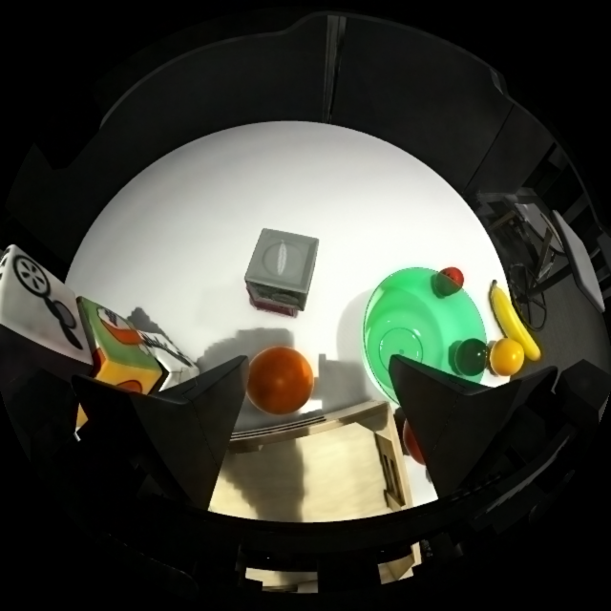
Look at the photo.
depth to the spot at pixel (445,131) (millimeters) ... 801
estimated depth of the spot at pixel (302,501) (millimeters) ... 185
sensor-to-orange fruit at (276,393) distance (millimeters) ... 179
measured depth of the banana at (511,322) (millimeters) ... 248
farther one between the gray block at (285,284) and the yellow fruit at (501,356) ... yellow fruit
